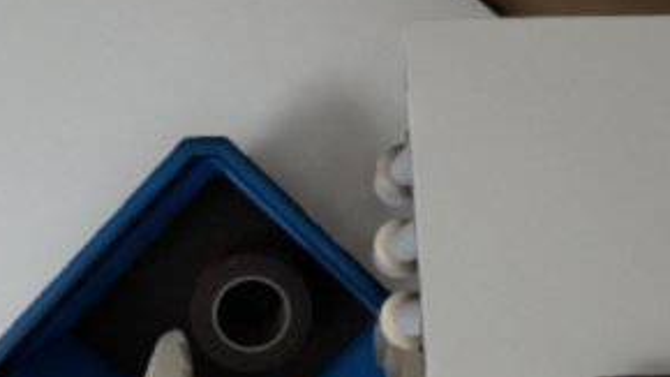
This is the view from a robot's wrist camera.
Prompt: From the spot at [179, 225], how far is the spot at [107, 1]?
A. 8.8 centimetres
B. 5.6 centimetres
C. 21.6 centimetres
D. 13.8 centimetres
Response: A.

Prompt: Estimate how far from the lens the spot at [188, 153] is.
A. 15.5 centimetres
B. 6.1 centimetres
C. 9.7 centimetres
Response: A.

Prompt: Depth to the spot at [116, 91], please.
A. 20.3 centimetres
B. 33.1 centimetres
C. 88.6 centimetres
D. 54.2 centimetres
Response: A.

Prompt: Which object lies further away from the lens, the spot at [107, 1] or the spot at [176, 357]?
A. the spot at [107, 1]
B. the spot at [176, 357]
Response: A.

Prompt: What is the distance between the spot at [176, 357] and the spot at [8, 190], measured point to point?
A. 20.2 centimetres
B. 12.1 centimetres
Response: B.

